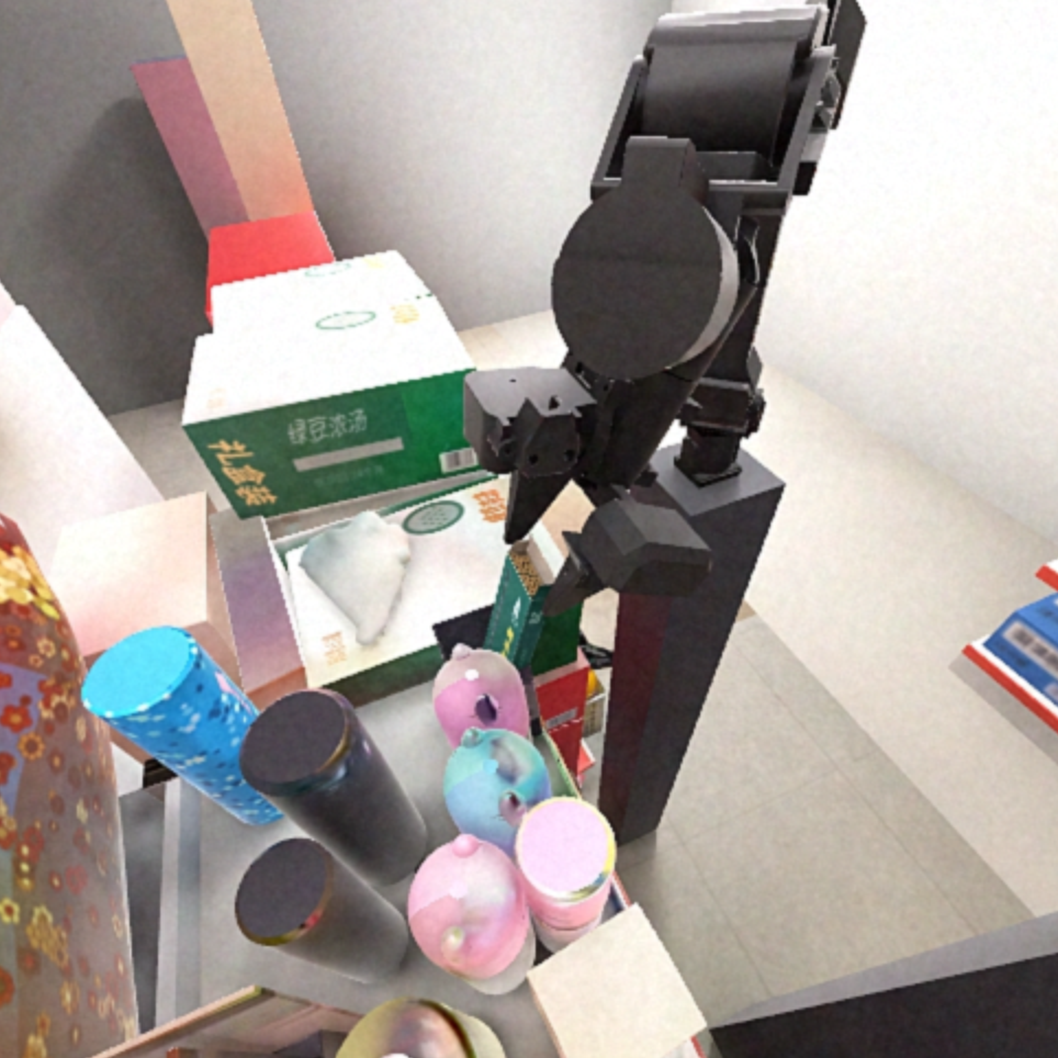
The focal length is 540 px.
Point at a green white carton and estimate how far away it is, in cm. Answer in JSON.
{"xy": [242, 409], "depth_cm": 51.7}
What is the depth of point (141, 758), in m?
0.653
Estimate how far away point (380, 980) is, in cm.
36.7
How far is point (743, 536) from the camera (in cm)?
72.6
